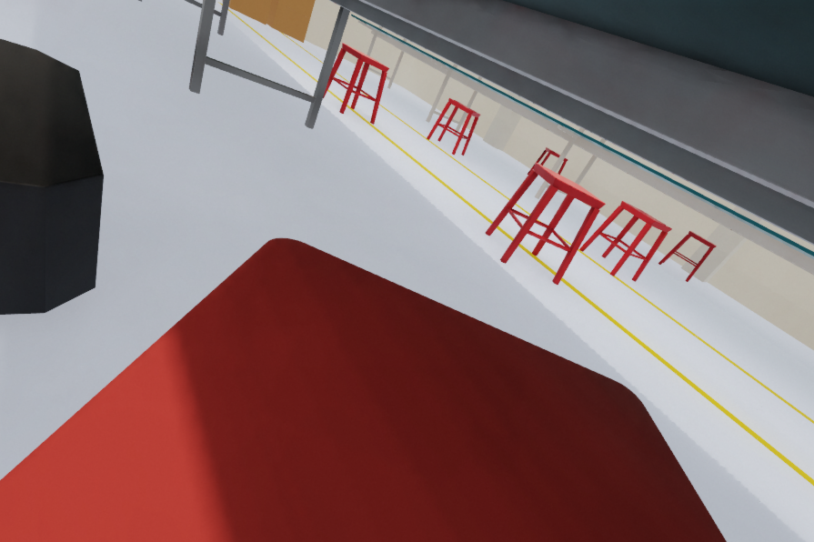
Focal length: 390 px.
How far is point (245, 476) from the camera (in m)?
0.125
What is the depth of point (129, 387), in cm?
13.2
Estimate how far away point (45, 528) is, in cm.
9.5
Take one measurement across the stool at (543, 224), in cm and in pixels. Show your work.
Real size: about 43.8 cm
Edge pixels: (506, 203), (579, 246)
Size in the image = sqrt((579 - 506)^2 + (246 - 203)^2) = 85 px
